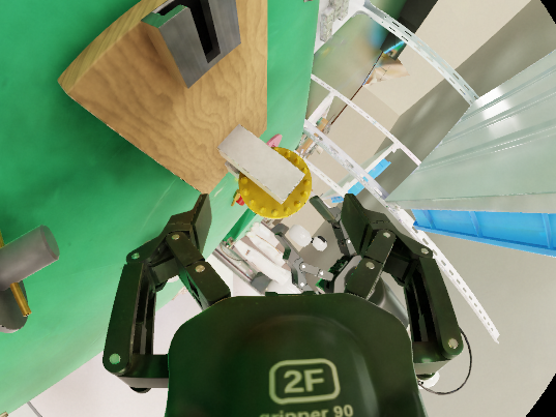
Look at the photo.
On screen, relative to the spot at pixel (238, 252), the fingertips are higher.
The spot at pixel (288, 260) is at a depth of 0.268 metres.
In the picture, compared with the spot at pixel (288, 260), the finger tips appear higher.
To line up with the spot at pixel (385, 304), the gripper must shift right.
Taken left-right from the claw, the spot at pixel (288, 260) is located 0.020 metres to the right.
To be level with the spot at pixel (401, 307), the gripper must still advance 0.023 metres.
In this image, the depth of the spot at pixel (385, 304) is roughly 0.262 metres.
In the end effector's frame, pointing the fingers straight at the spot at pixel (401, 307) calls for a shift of 0.191 metres to the right and 0.189 metres down.
